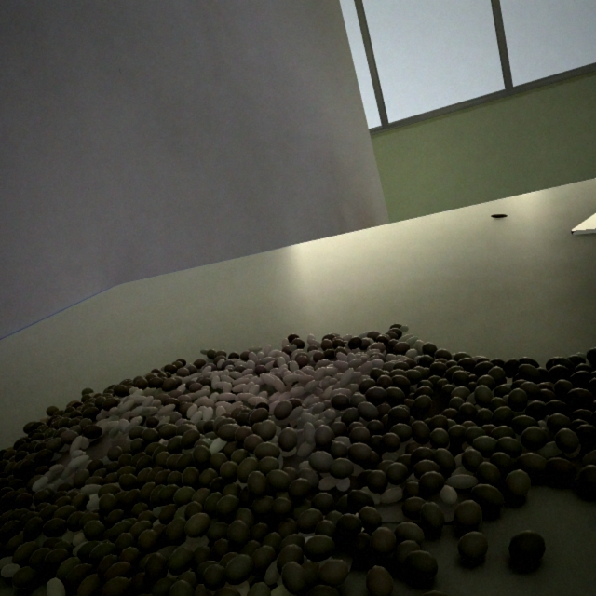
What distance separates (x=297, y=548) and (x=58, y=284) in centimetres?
45.3

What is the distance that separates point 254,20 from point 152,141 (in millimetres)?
558

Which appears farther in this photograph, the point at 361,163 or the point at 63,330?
the point at 361,163

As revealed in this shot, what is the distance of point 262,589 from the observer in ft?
0.248

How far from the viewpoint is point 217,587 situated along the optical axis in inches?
3.14

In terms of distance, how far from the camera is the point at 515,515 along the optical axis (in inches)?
3.29

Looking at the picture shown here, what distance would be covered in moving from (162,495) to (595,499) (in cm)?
7.7

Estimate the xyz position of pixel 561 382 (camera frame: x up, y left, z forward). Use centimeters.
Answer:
(-1.8, -5.5, 10.8)

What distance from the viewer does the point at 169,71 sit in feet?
2.348

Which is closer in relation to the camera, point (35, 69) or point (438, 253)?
point (438, 253)

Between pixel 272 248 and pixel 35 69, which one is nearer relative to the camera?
pixel 35 69

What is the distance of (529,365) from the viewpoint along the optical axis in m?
0.115

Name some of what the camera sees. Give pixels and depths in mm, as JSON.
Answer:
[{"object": "bean", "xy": [416, 560], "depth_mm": 74}]

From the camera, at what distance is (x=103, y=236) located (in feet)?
1.774

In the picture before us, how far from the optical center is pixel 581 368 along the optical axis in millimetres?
113

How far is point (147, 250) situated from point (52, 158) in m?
0.148

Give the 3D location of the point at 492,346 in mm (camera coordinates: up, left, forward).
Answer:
(-14, -55, 146)

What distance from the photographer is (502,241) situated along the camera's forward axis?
25.9 cm
